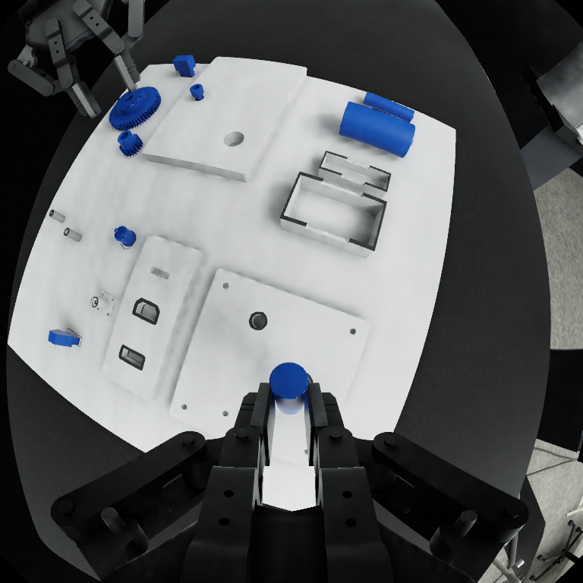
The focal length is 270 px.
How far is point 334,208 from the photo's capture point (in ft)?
0.646

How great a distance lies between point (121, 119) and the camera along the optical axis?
204 millimetres

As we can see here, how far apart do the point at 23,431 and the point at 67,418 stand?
0.101 metres

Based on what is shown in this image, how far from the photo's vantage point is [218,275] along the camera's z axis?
180 mm

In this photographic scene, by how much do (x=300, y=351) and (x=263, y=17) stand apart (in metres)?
0.464

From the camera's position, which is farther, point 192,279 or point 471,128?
point 471,128

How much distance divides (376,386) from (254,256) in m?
0.127

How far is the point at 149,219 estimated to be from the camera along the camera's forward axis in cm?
19.6

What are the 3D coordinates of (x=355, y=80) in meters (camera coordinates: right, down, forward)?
(0.071, -0.234, 0.230)

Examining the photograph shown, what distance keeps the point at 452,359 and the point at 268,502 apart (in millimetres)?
182

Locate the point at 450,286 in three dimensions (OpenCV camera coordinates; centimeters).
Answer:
(13.0, -0.4, 19.5)

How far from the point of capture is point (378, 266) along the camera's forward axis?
190mm

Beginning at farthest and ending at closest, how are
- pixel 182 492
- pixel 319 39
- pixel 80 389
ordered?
pixel 319 39 → pixel 80 389 → pixel 182 492

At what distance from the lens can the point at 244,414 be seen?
0.337 ft

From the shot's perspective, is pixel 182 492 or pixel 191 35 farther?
pixel 191 35

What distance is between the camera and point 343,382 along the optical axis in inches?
6.65

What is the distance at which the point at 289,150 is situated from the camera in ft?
0.673

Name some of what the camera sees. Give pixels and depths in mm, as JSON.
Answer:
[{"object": "large blue gear", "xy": [137, 107], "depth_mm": 202}, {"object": "large blue cylinder", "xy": [373, 135], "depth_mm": 184}, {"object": "small blue block", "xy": [70, 340], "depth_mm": 167}, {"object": "thin blue rod", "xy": [368, 99], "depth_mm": 204}, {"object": "small blue gear", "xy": [135, 143], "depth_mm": 198}, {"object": "blue short cylinder", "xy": [292, 374], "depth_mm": 107}]
